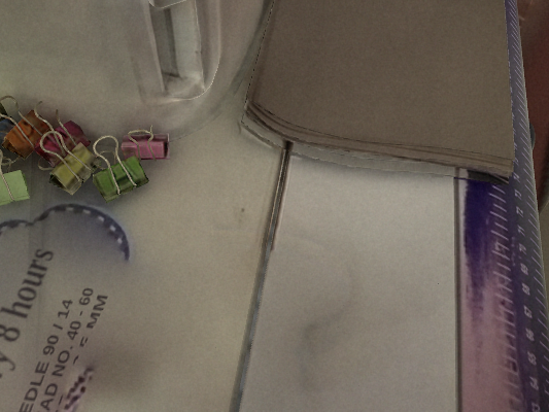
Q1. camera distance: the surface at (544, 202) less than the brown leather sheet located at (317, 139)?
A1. No

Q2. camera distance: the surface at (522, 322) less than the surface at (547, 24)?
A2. Yes

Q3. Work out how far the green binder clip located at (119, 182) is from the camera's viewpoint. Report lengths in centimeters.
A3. ~27.8 cm

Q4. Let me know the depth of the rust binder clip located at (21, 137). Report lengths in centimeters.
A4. ~28.5 cm

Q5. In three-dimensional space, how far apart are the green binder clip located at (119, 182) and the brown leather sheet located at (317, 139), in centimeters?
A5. ~8.6 cm

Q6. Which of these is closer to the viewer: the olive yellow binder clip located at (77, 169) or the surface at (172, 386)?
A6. The surface at (172, 386)

